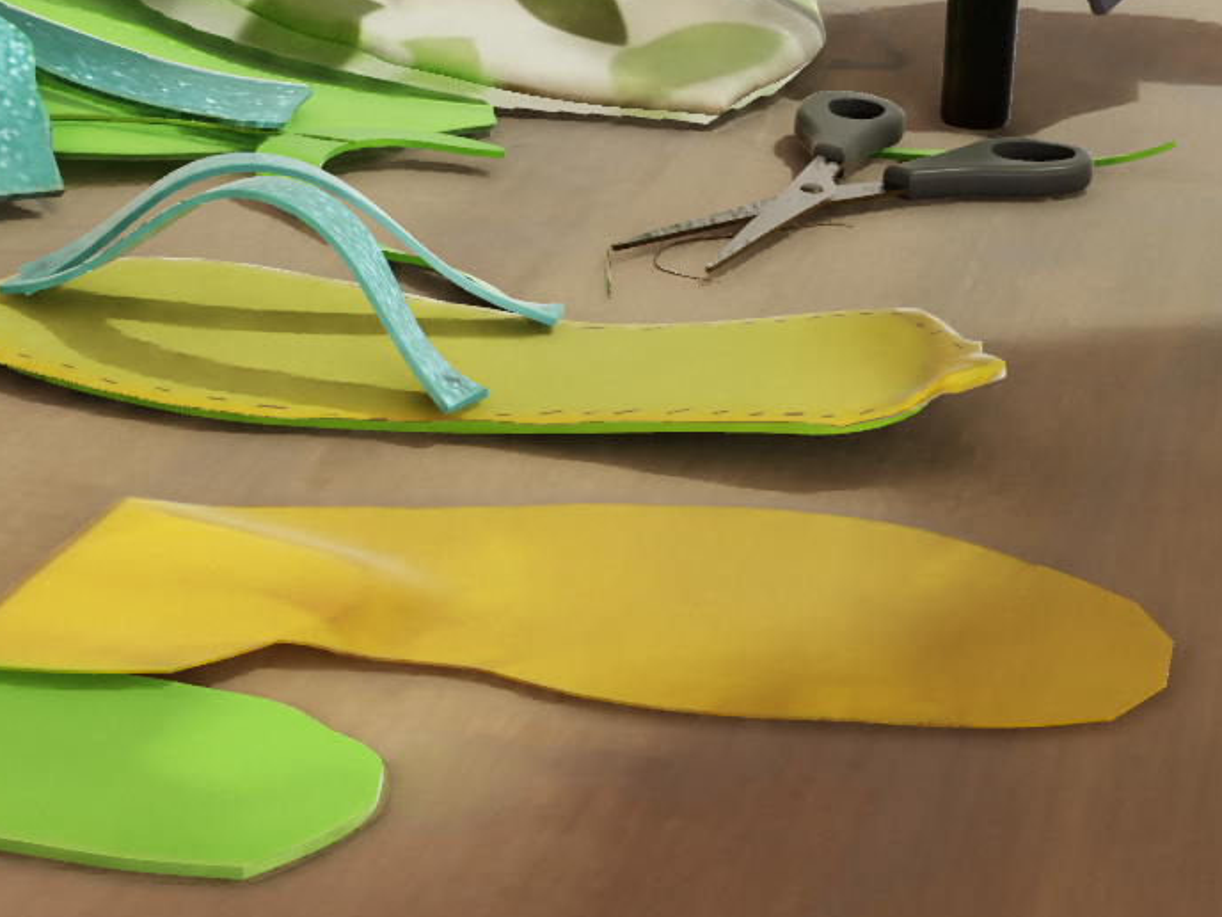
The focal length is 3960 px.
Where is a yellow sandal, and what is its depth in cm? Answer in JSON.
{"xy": [828, 374], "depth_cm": 81.9}
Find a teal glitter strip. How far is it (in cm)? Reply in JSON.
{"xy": [185, 87], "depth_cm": 100.8}
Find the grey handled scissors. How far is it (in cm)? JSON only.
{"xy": [869, 128], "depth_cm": 103.9}
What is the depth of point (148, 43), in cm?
104.8
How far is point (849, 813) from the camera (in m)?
0.648
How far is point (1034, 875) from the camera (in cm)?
63.0
